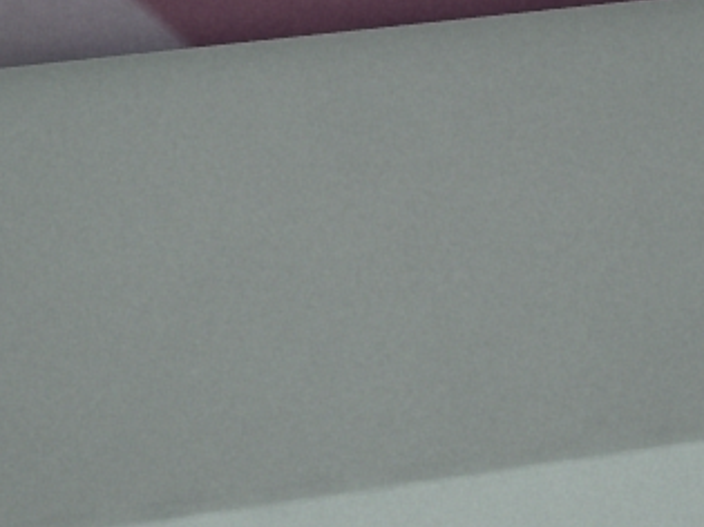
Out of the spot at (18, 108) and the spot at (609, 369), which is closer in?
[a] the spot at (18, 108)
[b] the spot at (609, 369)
[b] the spot at (609, 369)
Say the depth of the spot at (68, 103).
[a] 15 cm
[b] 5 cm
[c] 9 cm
[a] 15 cm
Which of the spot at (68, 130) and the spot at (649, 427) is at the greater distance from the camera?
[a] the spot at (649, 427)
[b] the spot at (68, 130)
[b] the spot at (68, 130)
